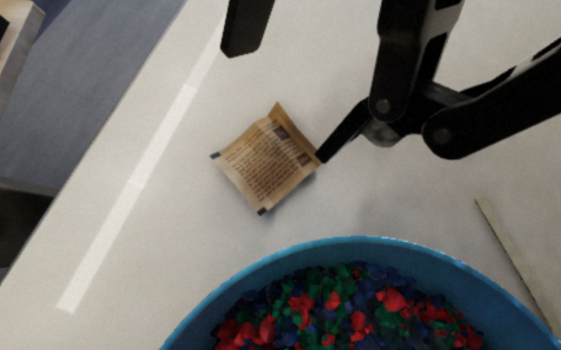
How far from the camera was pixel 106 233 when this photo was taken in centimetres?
17.4

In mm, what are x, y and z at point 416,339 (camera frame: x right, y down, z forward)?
(68, 81, 138)

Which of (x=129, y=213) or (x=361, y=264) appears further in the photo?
(x=129, y=213)

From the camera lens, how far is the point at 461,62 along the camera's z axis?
20.1cm

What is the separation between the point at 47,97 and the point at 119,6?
0.533 meters

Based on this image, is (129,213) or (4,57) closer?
(129,213)

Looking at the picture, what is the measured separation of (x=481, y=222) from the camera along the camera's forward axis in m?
0.173

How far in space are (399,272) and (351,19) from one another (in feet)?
0.634

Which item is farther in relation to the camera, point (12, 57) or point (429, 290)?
point (12, 57)

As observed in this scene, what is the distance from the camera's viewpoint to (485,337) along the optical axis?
122 millimetres

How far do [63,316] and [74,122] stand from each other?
1.233 metres

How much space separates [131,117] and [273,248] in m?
0.134

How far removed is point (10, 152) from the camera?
109.6 centimetres

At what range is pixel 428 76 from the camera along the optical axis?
0.287ft

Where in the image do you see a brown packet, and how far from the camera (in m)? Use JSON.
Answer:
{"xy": [278, 145], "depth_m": 0.174}

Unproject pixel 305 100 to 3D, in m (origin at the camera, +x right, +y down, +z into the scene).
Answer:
(0.020, -0.056, 0.193)

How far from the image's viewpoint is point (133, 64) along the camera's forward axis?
1.185 metres

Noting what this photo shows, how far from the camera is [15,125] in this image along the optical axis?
1121mm
